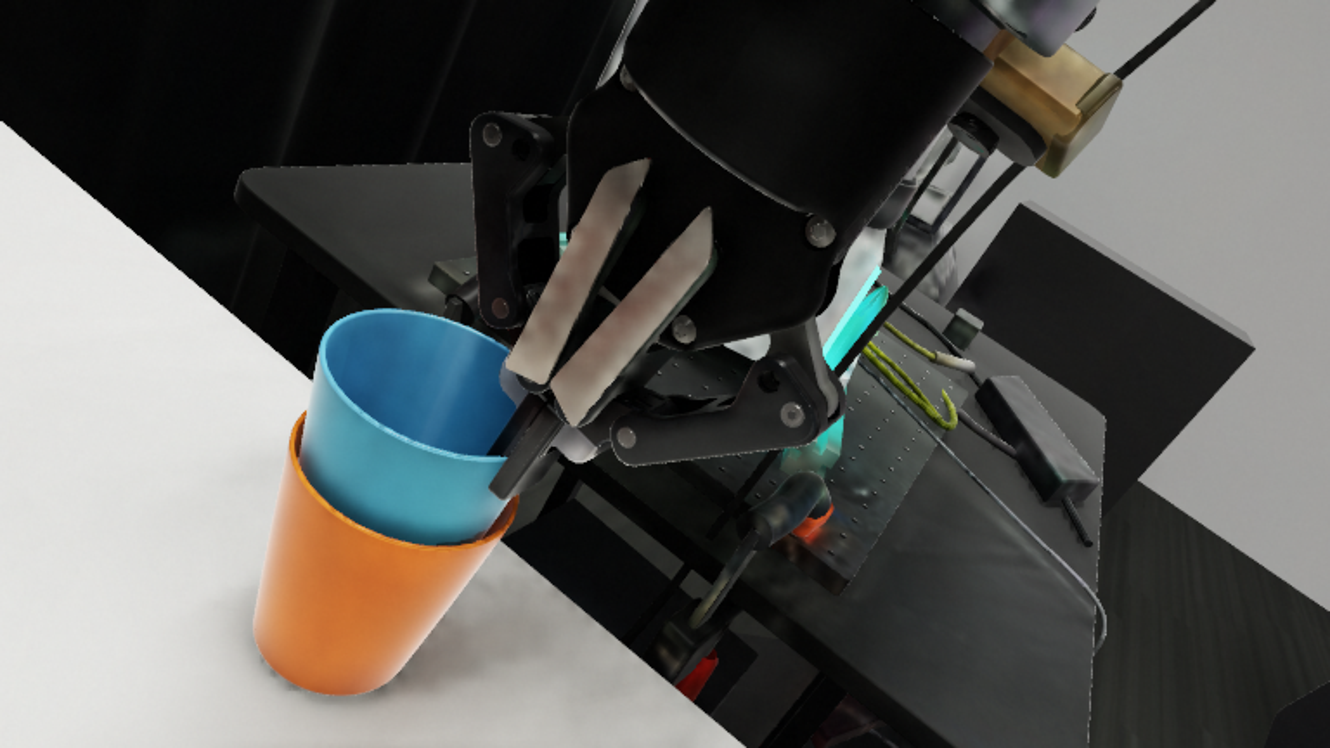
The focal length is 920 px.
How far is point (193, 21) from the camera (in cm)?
111.1
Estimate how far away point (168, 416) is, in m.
0.393
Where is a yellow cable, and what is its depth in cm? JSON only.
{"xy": [915, 400], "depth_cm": 76.3}
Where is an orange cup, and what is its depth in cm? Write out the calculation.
Pixel: (357, 589)
Opposite edges: (268, 534), (450, 607)
Size in pixels = √((450 − 268)² + (607 − 534)²) = 196 px
True size ≈ 6.3 cm
Depth = focal length × true size ÷ size in pixels = 920 × 6.3 ÷ 196 = 29.6 cm
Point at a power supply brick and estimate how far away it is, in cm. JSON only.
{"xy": [1041, 466], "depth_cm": 78.6}
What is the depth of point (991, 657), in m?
0.529
